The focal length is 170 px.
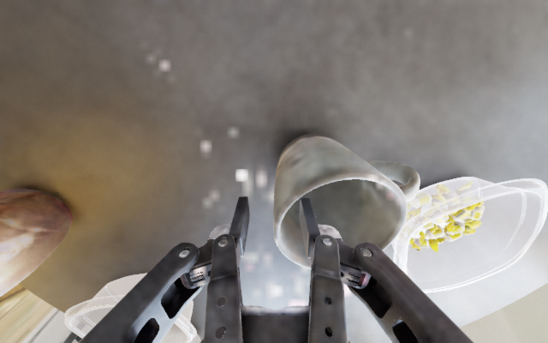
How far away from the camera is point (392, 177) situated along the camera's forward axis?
15.8cm

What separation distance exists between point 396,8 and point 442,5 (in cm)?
4.0

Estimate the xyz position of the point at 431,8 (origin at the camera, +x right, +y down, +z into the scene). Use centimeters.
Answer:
(13.4, -13.9, 14.5)

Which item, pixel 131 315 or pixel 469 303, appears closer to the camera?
pixel 131 315

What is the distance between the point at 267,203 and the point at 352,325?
453mm

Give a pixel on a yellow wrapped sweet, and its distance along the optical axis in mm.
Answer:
(474, 213), 243 mm

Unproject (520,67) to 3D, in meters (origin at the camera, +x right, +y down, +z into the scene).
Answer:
(0.245, -0.104, 0.170)

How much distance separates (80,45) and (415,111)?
1.072 ft

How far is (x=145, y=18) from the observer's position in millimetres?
141

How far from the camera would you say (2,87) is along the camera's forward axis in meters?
0.159

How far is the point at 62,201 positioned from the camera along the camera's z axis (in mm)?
221

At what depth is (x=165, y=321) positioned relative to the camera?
7.6 centimetres

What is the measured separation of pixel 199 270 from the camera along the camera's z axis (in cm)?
8.5

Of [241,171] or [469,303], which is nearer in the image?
[241,171]

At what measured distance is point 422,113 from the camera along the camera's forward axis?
0.187m

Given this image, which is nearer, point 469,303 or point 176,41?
point 176,41

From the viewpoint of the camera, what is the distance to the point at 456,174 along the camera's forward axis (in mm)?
228

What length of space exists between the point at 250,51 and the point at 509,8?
228mm
